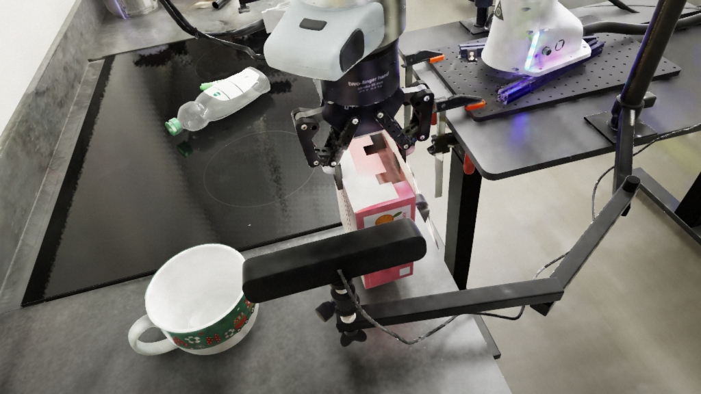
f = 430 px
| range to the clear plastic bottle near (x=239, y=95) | 87.8 cm |
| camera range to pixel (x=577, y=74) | 91.8 cm |
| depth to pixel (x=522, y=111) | 86.6 cm |
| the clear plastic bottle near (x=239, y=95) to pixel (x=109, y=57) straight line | 53.9 cm |
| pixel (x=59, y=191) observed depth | 78.9 cm |
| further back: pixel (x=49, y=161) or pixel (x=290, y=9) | pixel (x=49, y=161) |
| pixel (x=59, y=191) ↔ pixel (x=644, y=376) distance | 164.4 cm |
